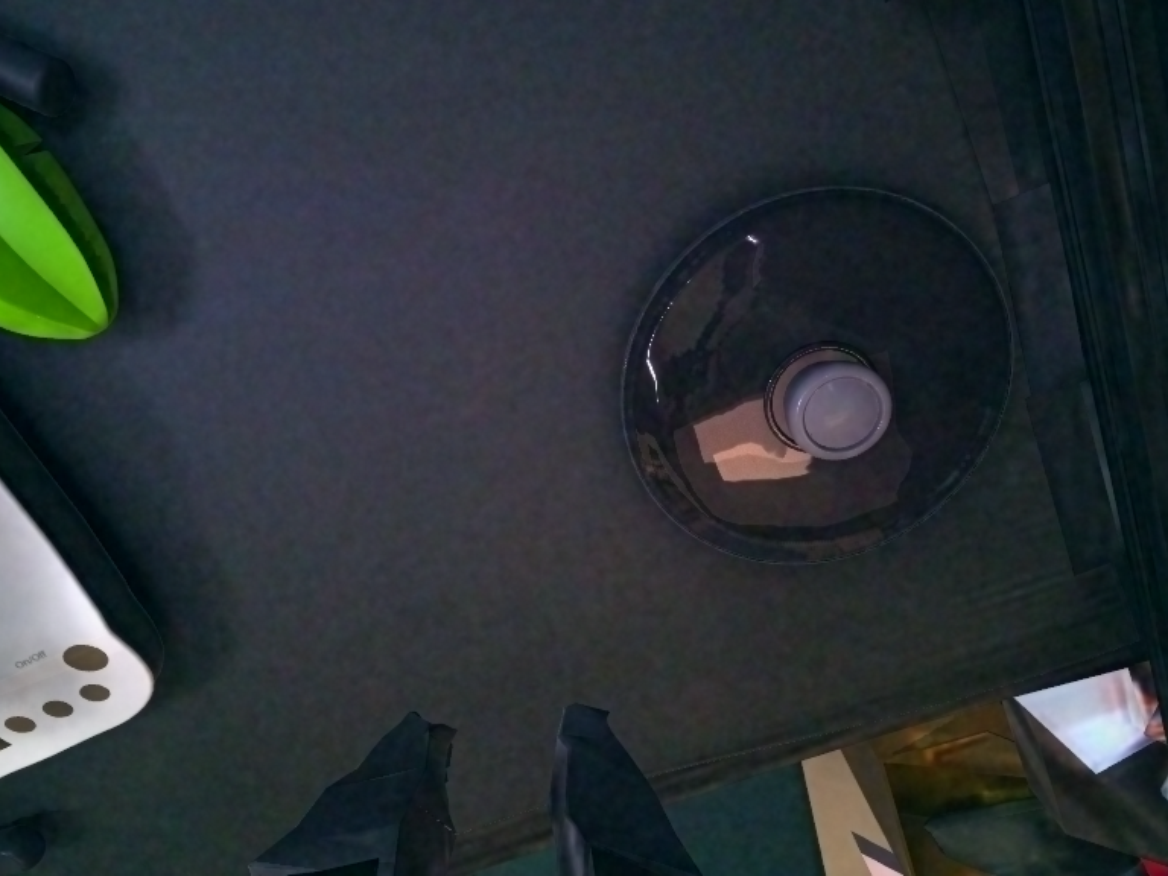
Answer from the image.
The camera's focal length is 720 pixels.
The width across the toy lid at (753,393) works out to 11 cm.
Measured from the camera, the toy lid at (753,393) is 21 cm away.
